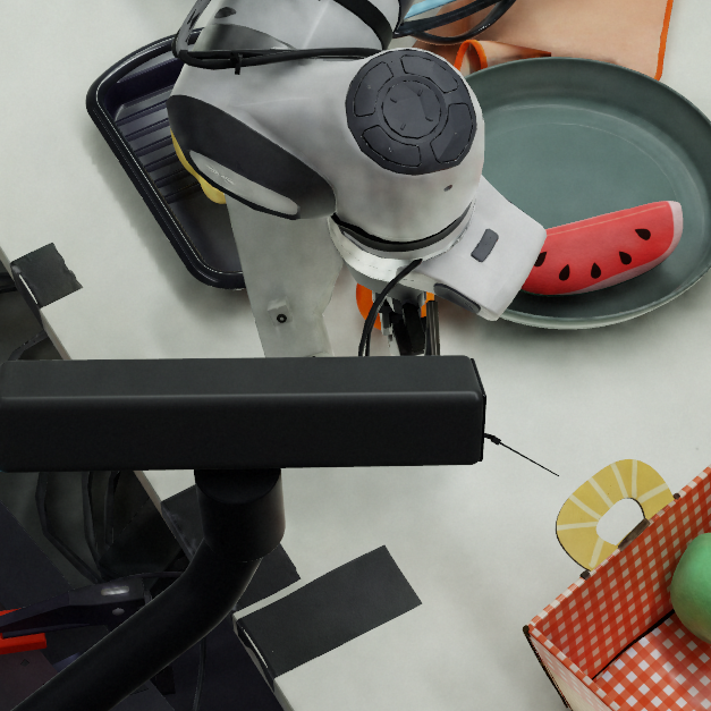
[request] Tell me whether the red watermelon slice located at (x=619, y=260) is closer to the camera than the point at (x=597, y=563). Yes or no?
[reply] no
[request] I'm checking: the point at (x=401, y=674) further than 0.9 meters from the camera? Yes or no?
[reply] yes
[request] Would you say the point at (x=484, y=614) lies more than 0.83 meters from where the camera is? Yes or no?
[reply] yes
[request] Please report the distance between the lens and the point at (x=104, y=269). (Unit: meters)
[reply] 1.43 meters
